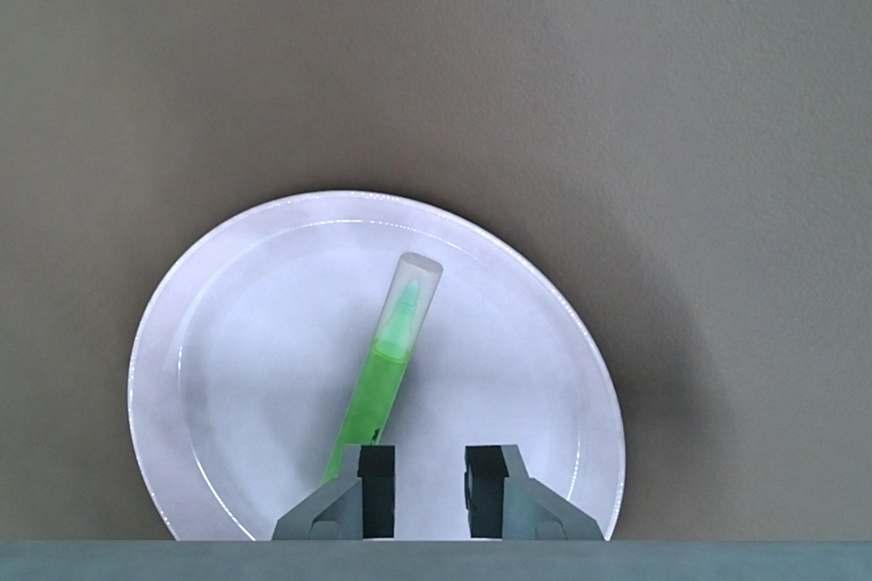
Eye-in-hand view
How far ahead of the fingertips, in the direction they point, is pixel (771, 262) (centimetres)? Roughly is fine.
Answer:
3 centimetres
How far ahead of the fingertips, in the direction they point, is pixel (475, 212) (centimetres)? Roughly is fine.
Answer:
5 centimetres
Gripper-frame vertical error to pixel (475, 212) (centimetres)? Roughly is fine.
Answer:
Up 6 centimetres
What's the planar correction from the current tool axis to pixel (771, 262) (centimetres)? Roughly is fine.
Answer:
Right 11 centimetres, then up 5 centimetres
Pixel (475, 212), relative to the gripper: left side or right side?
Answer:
Right
